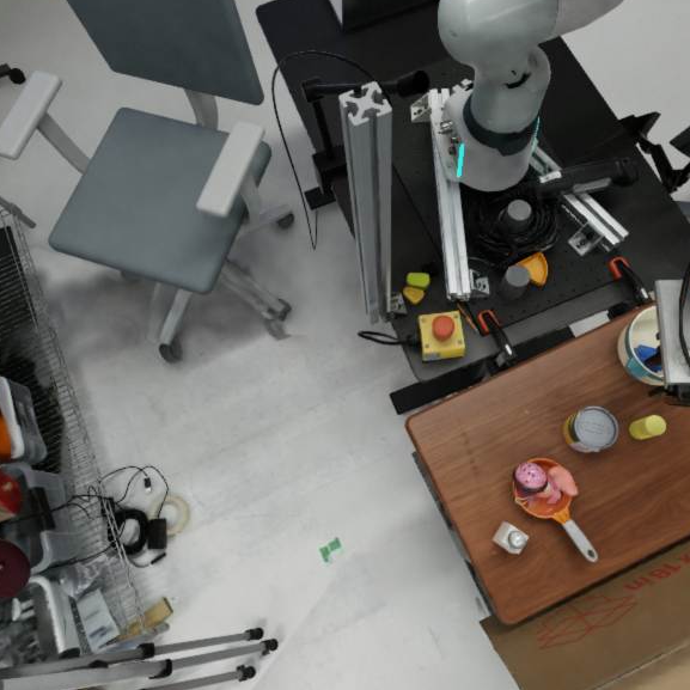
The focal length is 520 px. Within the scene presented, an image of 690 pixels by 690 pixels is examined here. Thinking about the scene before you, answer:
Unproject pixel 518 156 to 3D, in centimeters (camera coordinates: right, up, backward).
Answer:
(30.1, 32.7, -89.8)

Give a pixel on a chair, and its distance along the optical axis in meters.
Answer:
(163,179), 1.386 meters

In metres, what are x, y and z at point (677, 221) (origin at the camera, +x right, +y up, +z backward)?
(0.638, 0.236, -0.987)

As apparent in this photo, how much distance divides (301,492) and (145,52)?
1249 mm

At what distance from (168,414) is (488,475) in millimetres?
1177

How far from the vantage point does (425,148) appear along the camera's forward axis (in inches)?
42.26

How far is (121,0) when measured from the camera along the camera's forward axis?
113.9cm

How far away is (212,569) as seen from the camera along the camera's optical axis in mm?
1542

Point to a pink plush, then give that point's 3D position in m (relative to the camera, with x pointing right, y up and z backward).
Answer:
(566, 482), at (0.335, -0.209, -0.780)

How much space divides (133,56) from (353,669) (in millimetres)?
1706

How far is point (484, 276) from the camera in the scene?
3.169 feet

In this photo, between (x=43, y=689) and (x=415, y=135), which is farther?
(x=415, y=135)

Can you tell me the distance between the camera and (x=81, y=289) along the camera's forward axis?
185.6 centimetres

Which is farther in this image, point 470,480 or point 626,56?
point 626,56

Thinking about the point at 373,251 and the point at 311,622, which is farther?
the point at 311,622

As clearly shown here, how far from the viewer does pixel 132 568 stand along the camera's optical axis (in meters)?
1.563

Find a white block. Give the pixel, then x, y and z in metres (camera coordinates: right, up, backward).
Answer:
(514, 538), at (0.242, -0.276, -0.733)

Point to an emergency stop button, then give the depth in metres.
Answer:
(446, 329), 0.858 metres

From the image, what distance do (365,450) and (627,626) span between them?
973mm

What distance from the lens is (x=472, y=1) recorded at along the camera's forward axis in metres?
0.618

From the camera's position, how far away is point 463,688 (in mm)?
1396
